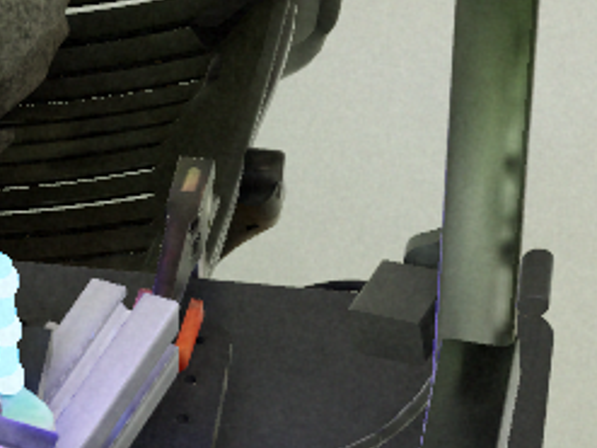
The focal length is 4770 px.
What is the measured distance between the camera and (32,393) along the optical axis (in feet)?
6.277

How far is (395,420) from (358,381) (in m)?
0.085

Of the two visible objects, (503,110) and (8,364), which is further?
(8,364)

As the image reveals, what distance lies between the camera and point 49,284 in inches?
81.71

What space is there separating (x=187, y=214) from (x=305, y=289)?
0.069 metres

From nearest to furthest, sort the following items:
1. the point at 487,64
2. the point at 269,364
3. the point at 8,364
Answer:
the point at 487,64 < the point at 8,364 < the point at 269,364

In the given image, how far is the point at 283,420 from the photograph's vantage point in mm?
2011

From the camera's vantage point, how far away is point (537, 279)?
1510 mm

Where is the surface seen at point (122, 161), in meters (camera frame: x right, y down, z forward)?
(-0.095, -0.034, 2.569)

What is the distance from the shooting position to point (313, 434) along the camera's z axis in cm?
200.4

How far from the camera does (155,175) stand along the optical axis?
2.553 meters

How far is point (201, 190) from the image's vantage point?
2.057 m

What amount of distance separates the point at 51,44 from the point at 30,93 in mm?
39

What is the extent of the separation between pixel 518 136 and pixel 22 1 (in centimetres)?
101.9

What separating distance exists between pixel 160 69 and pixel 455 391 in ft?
3.620

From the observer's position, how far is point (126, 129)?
2.595 m

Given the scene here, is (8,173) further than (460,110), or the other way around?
(8,173)

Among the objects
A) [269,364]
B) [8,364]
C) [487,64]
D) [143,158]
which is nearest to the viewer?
[487,64]

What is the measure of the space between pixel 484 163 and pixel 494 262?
4.1 centimetres

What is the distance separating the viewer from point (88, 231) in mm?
2547

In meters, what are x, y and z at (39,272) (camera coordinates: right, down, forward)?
(-0.113, 0.021, 2.082)

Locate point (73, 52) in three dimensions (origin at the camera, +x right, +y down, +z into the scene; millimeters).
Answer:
(-126, -96, 2675)

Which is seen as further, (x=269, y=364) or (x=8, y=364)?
(x=269, y=364)
